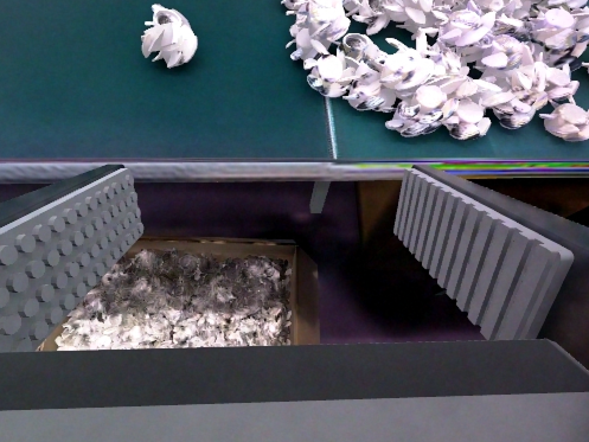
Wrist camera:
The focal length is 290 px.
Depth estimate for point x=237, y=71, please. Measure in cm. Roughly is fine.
Around 31 cm.
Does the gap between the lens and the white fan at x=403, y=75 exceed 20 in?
No.
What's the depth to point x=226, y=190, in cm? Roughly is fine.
Around 111 cm.
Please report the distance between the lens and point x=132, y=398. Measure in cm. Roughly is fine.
Around 2 cm.
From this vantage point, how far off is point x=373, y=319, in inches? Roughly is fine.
Around 37 in.
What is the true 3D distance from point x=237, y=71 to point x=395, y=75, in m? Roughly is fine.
Around 0.16 m.
